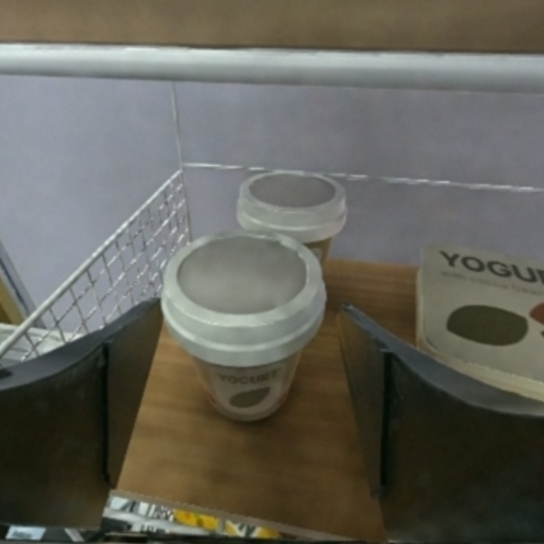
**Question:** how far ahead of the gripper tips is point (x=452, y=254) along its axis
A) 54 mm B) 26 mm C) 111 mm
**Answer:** A) 54 mm

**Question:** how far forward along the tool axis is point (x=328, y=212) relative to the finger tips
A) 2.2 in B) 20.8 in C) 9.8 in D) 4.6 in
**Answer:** A) 2.2 in

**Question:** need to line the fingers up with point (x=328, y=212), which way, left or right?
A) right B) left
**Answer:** A) right

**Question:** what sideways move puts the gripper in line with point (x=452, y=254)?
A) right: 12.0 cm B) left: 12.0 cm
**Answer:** A) right: 12.0 cm

